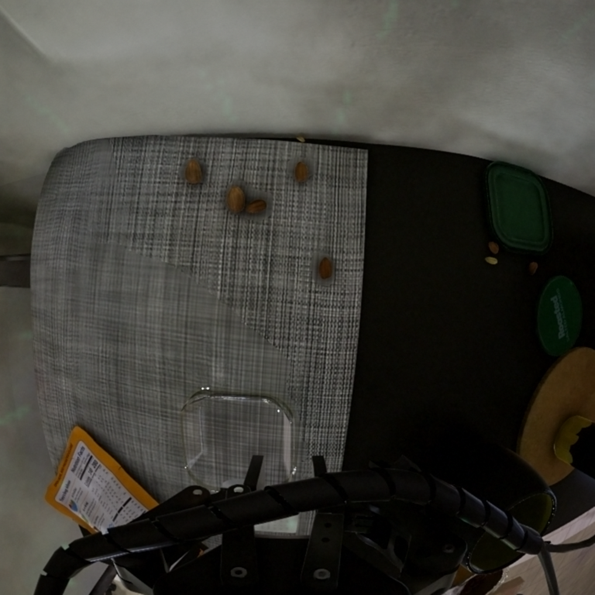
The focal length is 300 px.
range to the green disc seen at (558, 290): 24.3cm
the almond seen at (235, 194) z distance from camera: 22.9cm
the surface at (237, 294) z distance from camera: 23.8cm
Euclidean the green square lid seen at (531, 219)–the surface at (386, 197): 16.9cm
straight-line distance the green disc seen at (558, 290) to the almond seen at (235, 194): 33.9cm
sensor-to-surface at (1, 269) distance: 95.8cm
